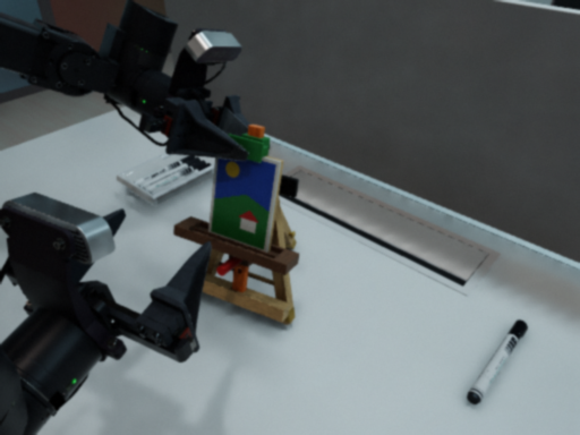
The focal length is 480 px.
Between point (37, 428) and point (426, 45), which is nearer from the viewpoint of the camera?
point (37, 428)

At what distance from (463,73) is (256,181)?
349mm

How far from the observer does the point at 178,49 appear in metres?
1.058

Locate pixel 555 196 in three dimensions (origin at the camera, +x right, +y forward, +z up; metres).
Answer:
(0.366, 0.664, 0.029)

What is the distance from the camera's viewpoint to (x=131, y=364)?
56.5 cm

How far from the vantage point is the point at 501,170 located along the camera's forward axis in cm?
69.8

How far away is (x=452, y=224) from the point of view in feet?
2.588

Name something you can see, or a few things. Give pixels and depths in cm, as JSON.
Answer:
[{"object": "dark brown wooden beam", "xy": [282, 258], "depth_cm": 53.3}, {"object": "canvas", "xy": [231, 212], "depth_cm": 55.7}, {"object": "clear box", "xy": [163, 196], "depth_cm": 81.6}, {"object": "beige rectangular panel", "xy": [448, 248], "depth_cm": 73.8}, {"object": "clamp", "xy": [262, 150], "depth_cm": 51.2}]

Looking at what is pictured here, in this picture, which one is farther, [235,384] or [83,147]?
[83,147]

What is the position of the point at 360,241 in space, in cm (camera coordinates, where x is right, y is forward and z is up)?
(11.0, 74.8, -3.8)

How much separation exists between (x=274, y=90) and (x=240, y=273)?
453 millimetres

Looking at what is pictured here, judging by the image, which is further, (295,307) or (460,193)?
(460,193)

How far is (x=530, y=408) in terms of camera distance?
525 mm

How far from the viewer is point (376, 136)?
2.676ft

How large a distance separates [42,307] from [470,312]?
1.686ft

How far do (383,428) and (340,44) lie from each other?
57.0 centimetres

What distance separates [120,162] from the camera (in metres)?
0.938

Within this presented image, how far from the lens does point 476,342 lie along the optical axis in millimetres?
596
